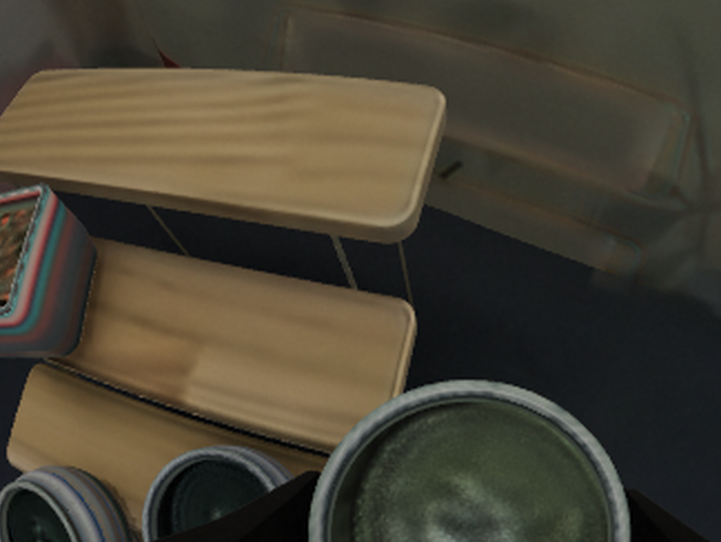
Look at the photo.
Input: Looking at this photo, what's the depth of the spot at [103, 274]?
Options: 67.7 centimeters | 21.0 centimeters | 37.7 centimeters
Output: 21.0 centimeters
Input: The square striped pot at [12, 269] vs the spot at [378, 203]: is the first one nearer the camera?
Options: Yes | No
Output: No
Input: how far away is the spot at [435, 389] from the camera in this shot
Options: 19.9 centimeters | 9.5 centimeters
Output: 9.5 centimeters
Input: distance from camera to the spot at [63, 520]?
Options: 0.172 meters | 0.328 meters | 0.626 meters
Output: 0.172 meters
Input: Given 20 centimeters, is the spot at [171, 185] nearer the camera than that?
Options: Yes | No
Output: Yes
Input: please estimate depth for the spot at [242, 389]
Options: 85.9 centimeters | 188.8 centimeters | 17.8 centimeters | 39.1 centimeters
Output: 17.8 centimeters
